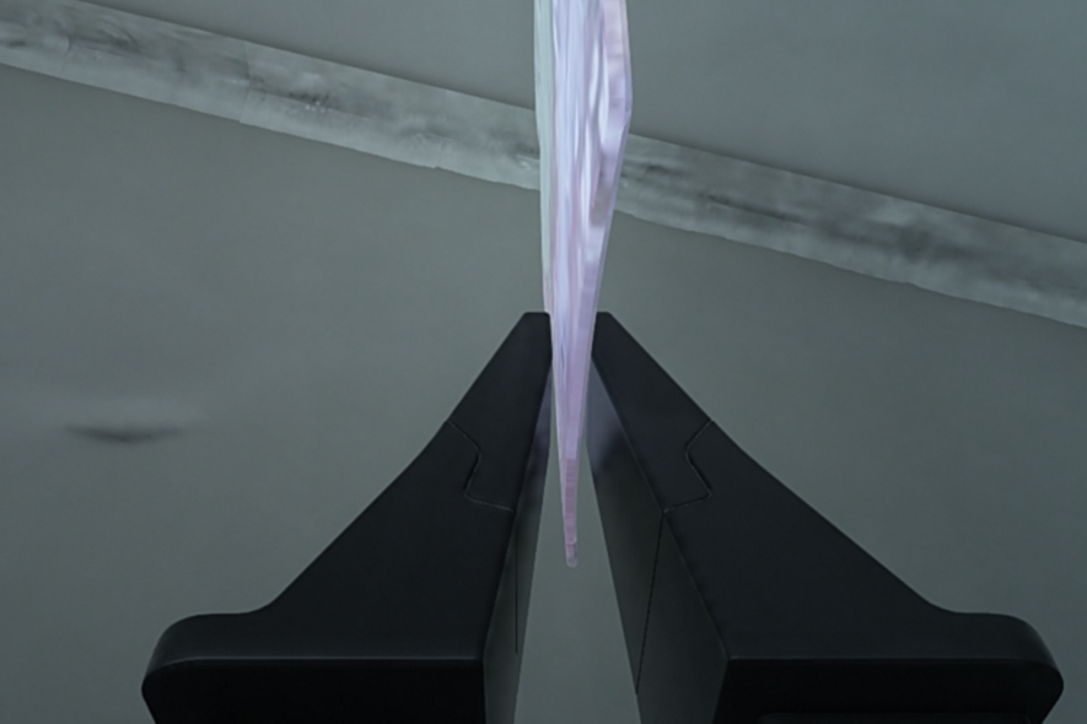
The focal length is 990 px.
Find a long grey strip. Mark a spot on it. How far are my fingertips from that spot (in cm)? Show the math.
Where the fingertips would meet: pixel (570, 328), depth ≈ 15.1 cm
Long grey strip: pixel (811, 221), depth ≈ 32.0 cm
Forward = object depth - fingertip depth = 32.0 - 15.1 = 16.9 cm
Right of the fingertips ≈ 8.6 cm
Down from the fingertips ≈ -2.2 cm
Total distance = √(forward² + right² + down²) = √(16.9² + 8.6² + (-2.2)²) = 19.1 cm
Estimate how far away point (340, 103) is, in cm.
33.9
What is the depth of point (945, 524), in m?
0.28
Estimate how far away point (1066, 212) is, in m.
0.29
